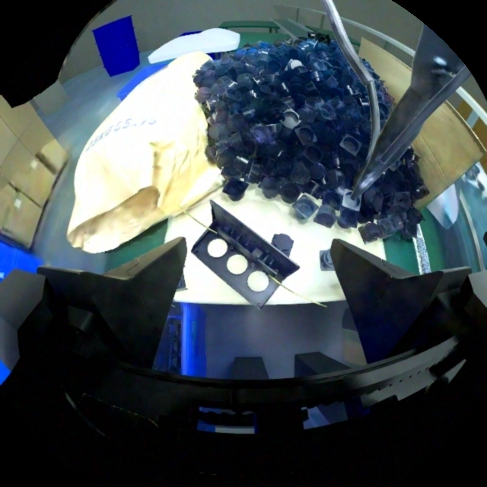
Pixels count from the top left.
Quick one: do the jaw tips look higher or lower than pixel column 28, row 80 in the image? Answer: lower
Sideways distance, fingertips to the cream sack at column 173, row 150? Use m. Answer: left: 0.135 meters
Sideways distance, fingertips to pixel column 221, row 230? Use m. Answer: left: 0.053 meters
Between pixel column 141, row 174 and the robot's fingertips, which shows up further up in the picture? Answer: pixel column 141, row 174
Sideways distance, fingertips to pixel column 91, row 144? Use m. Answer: left: 0.346 meters
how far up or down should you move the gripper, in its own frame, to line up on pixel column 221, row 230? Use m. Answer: down: 0.099 meters
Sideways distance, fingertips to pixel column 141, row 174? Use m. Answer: left: 0.179 meters
